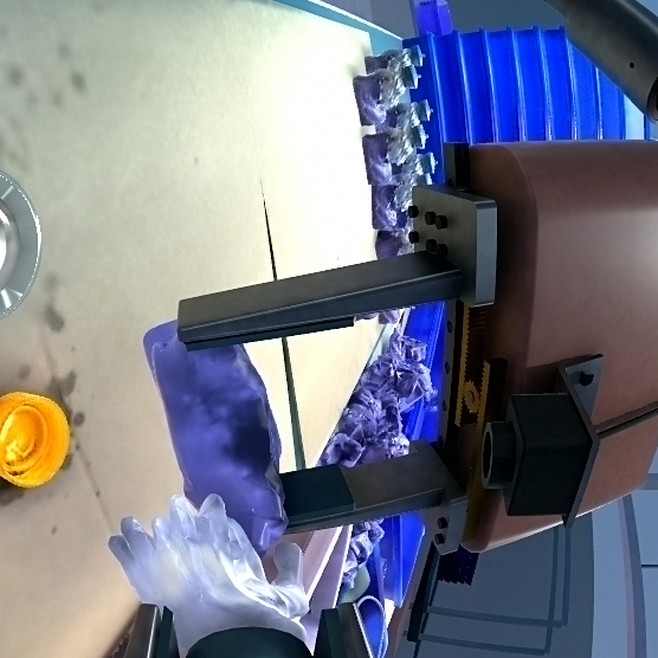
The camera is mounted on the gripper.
Distance of the blue tray located at (453, 111) from the lens? Tell me briefly.
The camera is 35.1 inches from the blue tray located at (453, 111).
Checking: how far is the spot at (225, 452) from my camera right now? Tell me briefly.
It's about 5.0 inches away.
From the camera's point of view, which is nearer: the spot at (69, 217) or the spot at (148, 607)? Tell me briefly.
I'd say the spot at (148, 607).
Give me the depth of the spot at (79, 147). Tell me briefly.
Roughly 6.5 inches.
Which one is more distant from the lens: the spot at (147, 7) or the spot at (572, 510)? Tell me briefly.
Farther: the spot at (147, 7)
Depth to the spot at (626, 368), please. Tell me briefly.
5.6 inches or so.
How much distance lies between the blue tray located at (453, 111) and the spot at (147, 7), point to point? Tell me briefly.
Straight line: 32.5 inches.
